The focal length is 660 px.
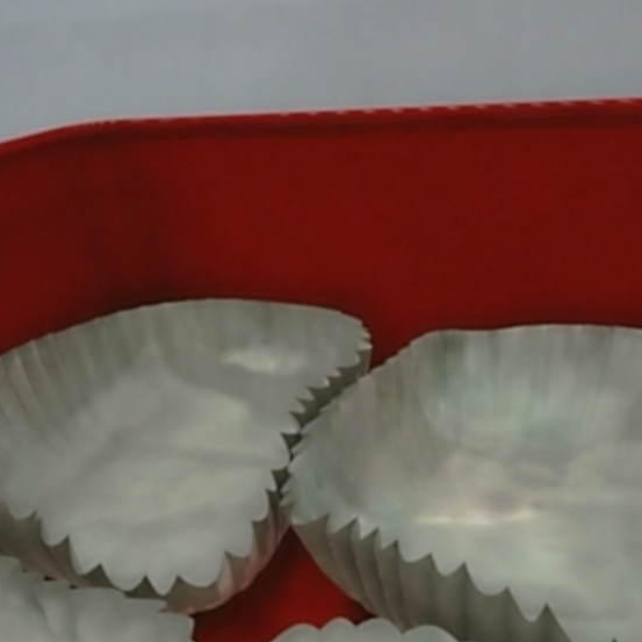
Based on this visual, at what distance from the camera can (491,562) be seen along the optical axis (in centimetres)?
10.2

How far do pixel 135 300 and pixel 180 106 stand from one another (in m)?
0.129

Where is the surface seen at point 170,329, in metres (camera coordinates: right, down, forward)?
(-0.035, 0.003, 0.161)

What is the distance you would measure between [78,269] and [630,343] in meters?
0.120

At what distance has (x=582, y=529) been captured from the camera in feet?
0.347

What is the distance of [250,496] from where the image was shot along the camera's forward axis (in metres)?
0.127

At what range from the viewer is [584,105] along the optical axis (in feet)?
0.372

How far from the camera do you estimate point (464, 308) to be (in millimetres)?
140

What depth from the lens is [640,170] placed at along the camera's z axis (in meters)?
0.116

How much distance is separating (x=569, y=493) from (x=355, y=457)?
40 mm

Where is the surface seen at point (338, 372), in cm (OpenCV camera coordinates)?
(0.3, 1.0, 11.7)

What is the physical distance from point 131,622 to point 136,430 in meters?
0.076

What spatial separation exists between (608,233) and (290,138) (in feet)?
0.215

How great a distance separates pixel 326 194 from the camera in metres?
0.142

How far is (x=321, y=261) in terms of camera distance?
149 mm

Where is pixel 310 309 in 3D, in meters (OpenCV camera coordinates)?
(-0.002, -0.002, 0.151)

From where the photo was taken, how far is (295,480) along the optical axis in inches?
3.65
